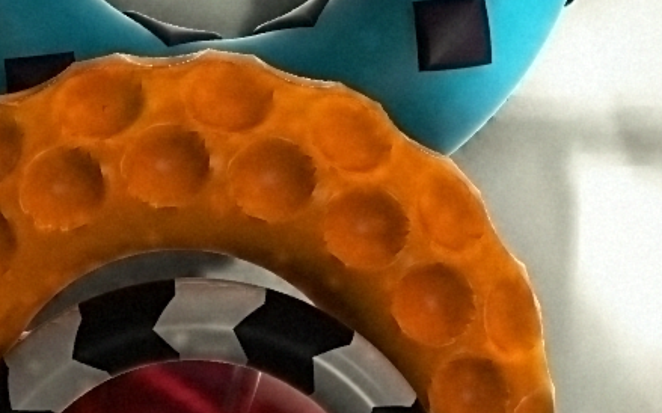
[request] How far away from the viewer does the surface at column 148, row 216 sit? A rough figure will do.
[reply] approx. 17cm
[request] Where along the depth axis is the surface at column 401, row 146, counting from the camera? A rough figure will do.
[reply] approx. 18cm
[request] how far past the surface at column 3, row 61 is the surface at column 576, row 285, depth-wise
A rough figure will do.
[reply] approx. 4cm
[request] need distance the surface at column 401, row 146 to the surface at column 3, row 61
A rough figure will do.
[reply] approx. 5cm
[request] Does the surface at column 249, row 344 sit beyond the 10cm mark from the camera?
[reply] yes
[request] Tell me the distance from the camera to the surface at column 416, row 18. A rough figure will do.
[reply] approx. 19cm
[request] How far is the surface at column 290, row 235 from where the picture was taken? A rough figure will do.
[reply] approx. 17cm
